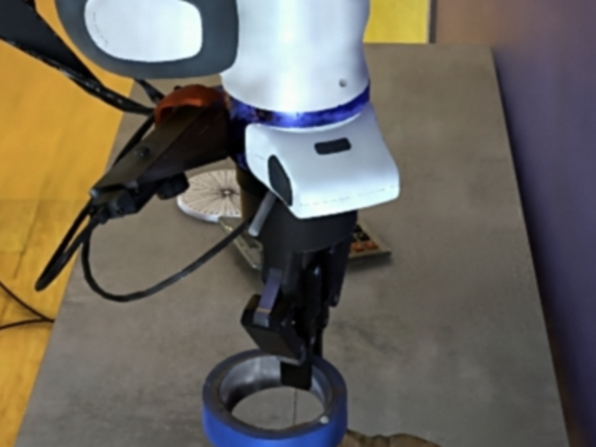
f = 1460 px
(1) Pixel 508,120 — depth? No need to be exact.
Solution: 1.7 meters
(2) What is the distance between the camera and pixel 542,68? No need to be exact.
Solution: 1.5 meters
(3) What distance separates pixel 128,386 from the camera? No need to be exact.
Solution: 1.2 meters
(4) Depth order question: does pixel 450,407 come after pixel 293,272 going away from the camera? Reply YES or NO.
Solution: YES
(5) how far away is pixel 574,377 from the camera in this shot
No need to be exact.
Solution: 1.3 meters
